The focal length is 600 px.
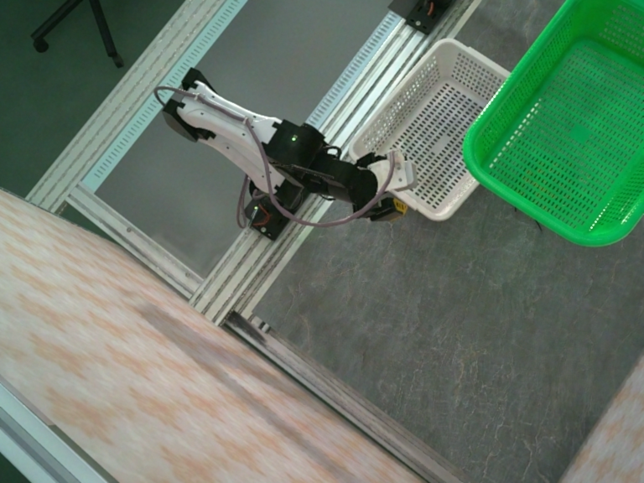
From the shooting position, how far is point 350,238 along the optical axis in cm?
132.2

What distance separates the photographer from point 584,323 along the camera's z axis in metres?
1.210

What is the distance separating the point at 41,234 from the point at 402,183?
1.866 feet

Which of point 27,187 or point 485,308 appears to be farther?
point 27,187

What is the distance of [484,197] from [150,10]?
1815 millimetres

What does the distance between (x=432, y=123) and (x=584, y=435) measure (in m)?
0.723

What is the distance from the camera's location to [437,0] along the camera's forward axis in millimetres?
1393

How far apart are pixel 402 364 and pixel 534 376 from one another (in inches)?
10.34

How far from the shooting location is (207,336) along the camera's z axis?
110.0cm

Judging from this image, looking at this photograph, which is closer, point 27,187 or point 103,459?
point 103,459

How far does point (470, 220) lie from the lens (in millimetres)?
1293

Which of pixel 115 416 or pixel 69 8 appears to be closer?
pixel 115 416

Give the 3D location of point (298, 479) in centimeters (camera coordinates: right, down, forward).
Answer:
(-2.4, 24.5, 61.6)

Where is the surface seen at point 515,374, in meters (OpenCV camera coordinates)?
(0.390, 0.268, 1.206)

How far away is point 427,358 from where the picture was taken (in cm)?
123.8

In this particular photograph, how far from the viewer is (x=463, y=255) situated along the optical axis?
4.193ft

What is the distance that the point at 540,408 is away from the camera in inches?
46.61
